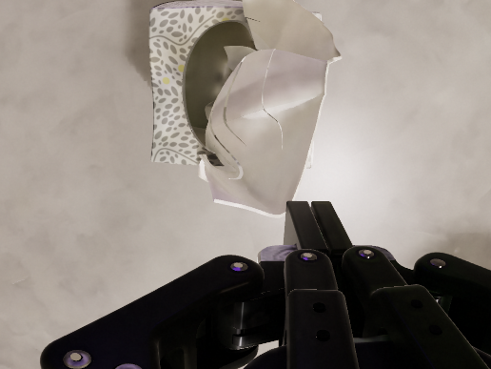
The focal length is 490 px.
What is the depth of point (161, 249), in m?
0.499
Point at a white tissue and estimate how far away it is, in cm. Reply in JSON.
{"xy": [292, 74], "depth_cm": 23.6}
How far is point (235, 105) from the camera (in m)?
0.275
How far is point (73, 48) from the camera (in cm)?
44.4
